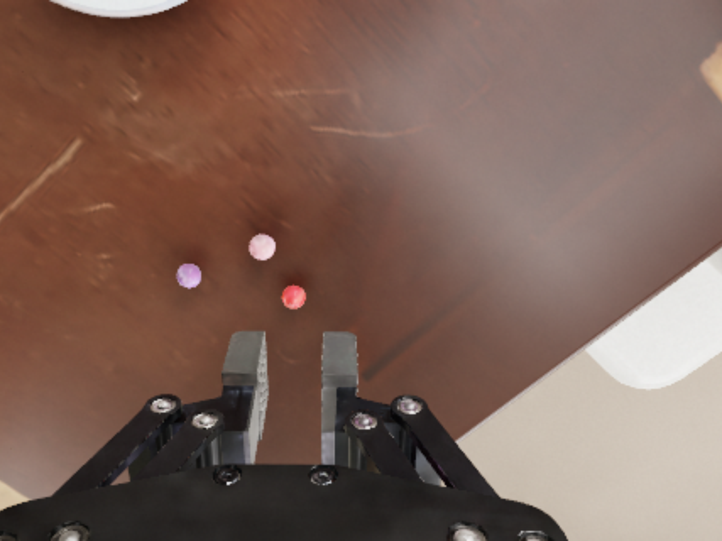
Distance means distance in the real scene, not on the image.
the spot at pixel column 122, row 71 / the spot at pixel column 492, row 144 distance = 9.6 centimeters
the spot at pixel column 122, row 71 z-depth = 17.3 centimeters
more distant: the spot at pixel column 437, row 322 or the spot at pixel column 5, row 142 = the spot at pixel column 437, row 322
